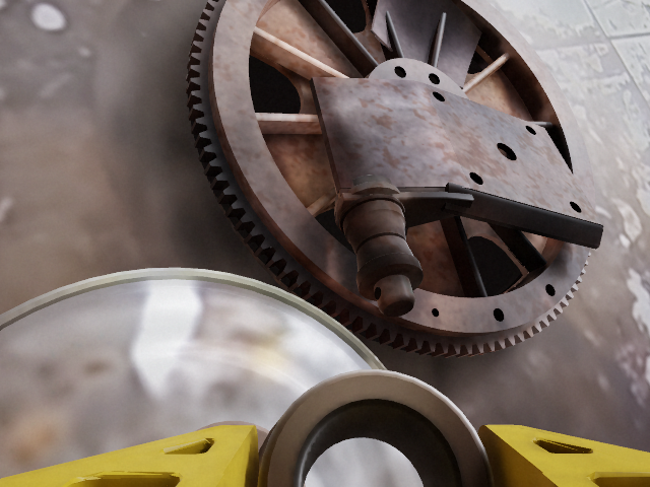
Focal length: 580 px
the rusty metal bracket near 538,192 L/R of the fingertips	Right
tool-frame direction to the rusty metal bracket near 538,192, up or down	Down
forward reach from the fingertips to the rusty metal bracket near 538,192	29.7 centimetres
